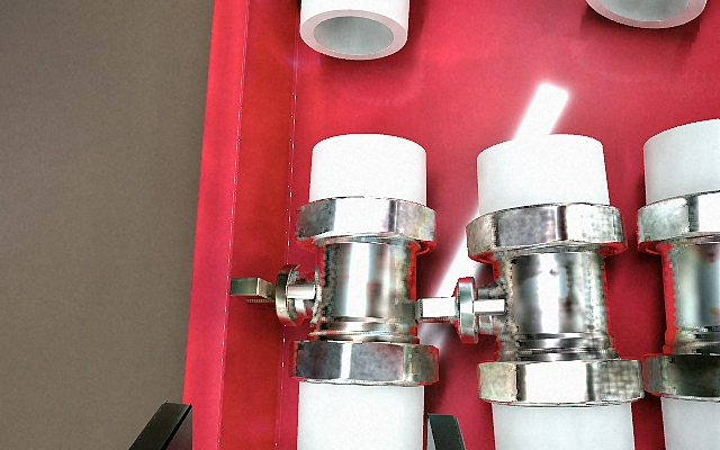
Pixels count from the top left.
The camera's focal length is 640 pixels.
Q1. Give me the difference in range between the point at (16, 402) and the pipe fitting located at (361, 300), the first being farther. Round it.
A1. around 7 cm

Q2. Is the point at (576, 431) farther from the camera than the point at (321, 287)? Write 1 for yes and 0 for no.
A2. 0

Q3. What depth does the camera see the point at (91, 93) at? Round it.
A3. around 29 cm

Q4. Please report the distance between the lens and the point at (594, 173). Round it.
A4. around 20 cm

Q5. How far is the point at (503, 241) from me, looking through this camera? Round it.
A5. around 19 cm

